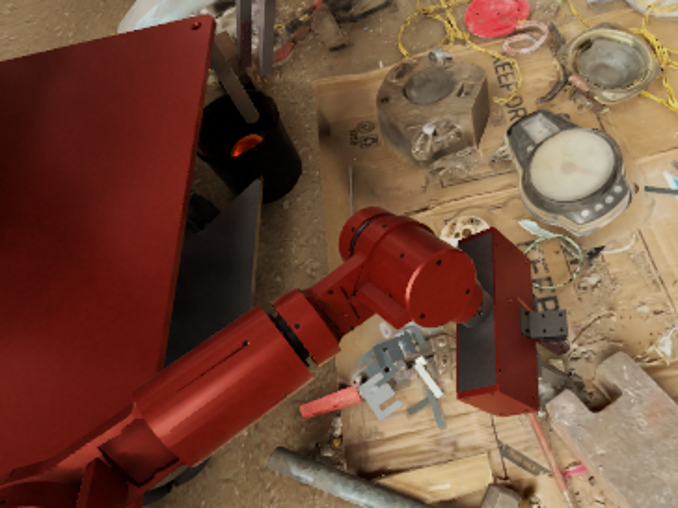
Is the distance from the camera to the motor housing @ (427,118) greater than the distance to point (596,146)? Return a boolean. true
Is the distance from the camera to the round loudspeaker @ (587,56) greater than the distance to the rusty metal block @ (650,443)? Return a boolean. true
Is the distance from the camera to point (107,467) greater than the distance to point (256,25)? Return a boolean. false
